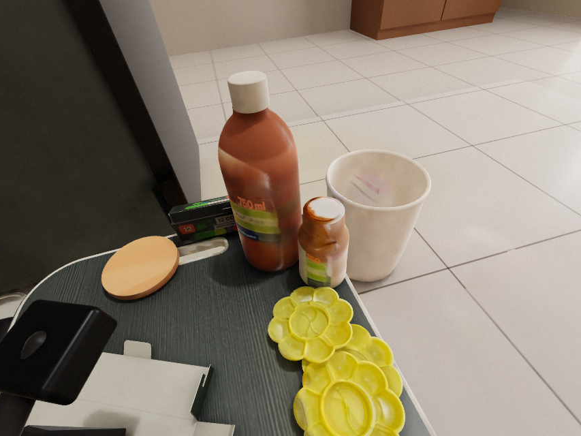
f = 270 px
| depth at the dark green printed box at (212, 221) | 0.35 m |
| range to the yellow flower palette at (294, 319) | 0.27 m |
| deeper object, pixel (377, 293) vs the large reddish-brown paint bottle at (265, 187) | pixel (377, 293) |
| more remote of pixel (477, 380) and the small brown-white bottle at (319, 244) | pixel (477, 380) |
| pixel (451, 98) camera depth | 1.23 m |
